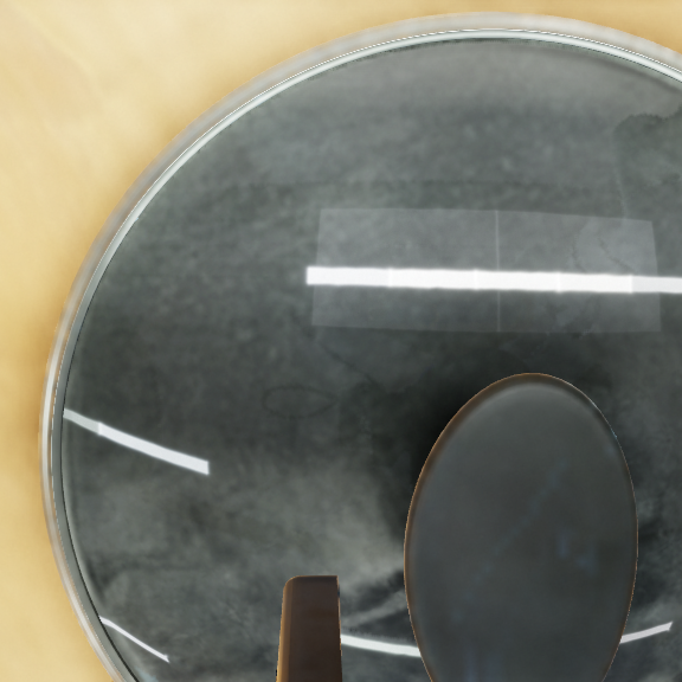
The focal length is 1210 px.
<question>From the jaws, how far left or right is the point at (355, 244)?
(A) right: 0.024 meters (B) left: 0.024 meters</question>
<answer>B</answer>
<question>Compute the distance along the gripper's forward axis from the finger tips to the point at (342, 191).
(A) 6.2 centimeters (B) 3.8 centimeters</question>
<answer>A</answer>
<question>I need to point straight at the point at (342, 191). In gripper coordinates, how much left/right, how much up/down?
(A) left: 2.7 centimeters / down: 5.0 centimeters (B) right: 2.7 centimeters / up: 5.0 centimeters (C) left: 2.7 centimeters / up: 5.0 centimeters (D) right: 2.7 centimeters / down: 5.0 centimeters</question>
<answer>C</answer>
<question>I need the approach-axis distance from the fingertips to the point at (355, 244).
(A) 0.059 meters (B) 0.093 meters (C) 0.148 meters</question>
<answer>A</answer>
